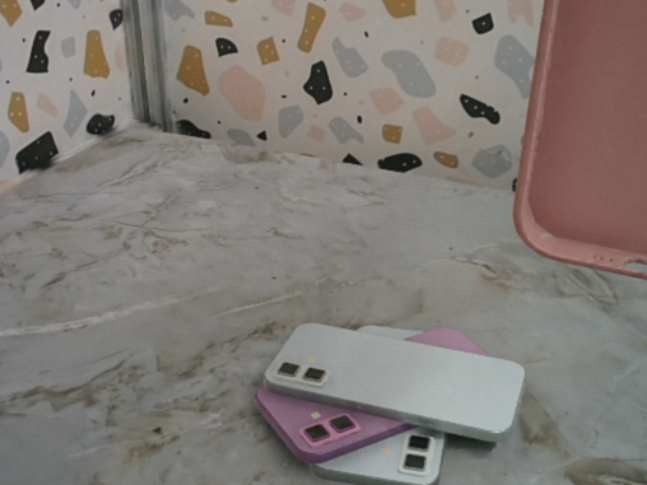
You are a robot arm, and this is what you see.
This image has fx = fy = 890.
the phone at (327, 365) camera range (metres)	0.53
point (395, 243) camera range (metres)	0.72
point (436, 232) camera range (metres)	0.74
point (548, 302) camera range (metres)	0.64
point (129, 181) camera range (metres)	0.84
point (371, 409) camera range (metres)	0.50
